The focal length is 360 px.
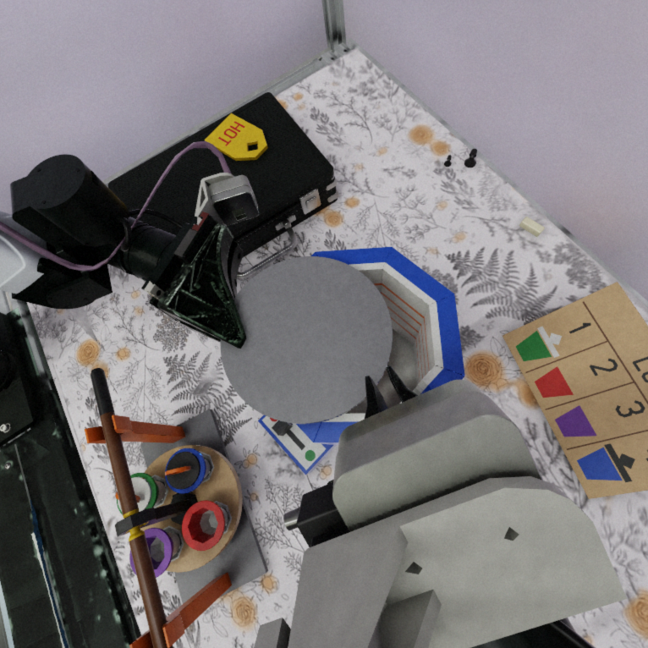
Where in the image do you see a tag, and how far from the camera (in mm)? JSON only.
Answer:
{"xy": [238, 132], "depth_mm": 544}

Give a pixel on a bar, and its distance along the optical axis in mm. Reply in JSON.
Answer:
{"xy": [97, 380], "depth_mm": 361}

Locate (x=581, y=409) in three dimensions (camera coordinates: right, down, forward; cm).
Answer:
(28.2, 9.3, 39.6)

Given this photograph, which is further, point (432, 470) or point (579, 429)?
point (579, 429)

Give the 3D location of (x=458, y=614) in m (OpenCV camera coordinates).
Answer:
(0.028, 0.059, 0.074)

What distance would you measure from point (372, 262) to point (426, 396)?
273mm

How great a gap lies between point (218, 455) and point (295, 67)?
73.4 cm

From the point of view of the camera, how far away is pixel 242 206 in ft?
1.24

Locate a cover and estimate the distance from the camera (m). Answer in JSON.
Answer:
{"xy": [316, 345], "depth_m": 0.326}

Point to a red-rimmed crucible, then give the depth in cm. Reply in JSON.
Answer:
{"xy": [203, 526], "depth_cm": 38.4}

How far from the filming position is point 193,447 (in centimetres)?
42.4

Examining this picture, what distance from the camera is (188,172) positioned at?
540 mm

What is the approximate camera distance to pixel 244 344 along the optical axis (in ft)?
1.10

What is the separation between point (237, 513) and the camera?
1.291 ft

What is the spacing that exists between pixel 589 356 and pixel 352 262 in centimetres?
28.0

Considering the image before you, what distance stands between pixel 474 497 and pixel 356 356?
0.25 metres

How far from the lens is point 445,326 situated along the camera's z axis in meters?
0.32

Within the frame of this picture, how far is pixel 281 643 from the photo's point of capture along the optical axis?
0.06 metres

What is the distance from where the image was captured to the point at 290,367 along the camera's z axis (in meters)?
0.32

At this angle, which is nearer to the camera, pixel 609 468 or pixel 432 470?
pixel 432 470
